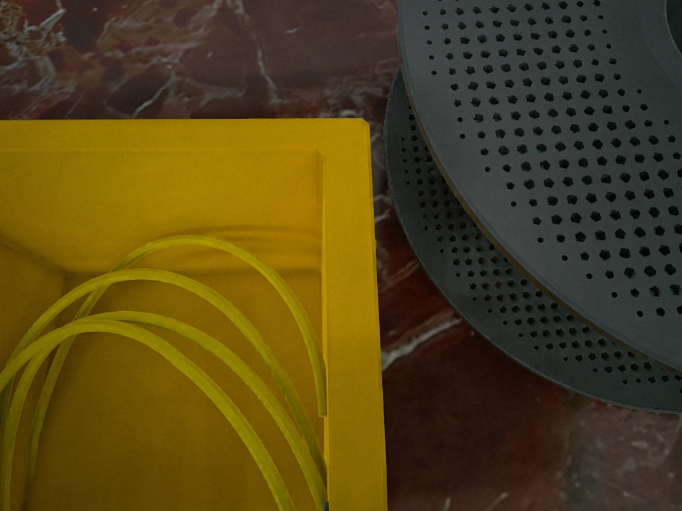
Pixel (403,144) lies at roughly 19.0cm from the camera.
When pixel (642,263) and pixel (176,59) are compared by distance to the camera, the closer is pixel (642,263).
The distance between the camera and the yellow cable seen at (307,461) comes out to 10.1cm.
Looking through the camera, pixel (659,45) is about 12.5cm away.
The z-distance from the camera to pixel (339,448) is 8.8cm.
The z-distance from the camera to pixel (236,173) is 11.5cm.
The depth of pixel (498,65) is 12.4cm.
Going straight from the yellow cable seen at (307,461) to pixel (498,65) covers 10.3cm.
